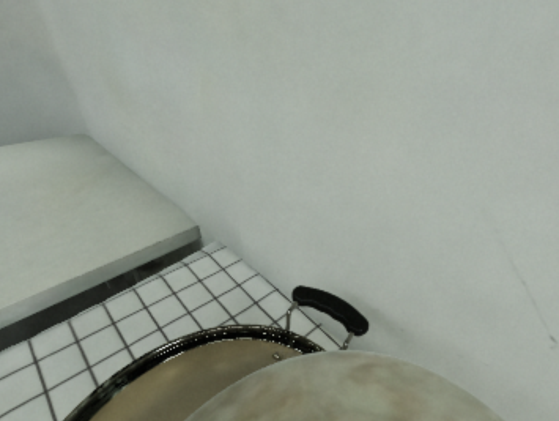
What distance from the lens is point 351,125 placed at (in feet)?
0.840

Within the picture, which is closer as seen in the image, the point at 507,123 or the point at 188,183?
the point at 507,123

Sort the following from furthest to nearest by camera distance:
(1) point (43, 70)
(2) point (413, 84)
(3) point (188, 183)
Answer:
(1) point (43, 70)
(3) point (188, 183)
(2) point (413, 84)

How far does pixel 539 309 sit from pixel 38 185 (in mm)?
905

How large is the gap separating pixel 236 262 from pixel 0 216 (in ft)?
1.469

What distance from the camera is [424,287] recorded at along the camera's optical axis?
0.823 ft

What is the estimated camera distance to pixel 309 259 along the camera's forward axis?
1.259 feet

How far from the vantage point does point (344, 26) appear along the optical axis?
23.1 centimetres

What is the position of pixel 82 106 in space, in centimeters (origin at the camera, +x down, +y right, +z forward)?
(-25.5, -46.2, 93.6)

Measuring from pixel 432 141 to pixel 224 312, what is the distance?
370mm

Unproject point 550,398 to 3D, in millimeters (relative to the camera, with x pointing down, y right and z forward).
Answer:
(151, 219, 186)

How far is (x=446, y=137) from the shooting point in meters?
0.193

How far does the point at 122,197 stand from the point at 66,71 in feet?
1.300

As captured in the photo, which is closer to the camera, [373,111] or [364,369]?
[364,369]

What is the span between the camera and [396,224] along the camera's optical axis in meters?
0.253

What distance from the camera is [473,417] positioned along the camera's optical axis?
0.369 ft

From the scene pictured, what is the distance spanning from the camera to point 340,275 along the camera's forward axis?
0.344 m

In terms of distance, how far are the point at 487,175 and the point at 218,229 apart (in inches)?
18.33

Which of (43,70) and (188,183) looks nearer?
(188,183)

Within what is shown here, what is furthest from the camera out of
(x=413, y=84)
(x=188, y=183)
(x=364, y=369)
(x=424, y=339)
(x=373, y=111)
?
(x=188, y=183)

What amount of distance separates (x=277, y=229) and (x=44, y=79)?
86.2cm

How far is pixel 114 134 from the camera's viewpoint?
82.6 centimetres

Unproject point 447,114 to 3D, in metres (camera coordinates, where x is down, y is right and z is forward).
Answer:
(-0.064, 0.118, 0.187)
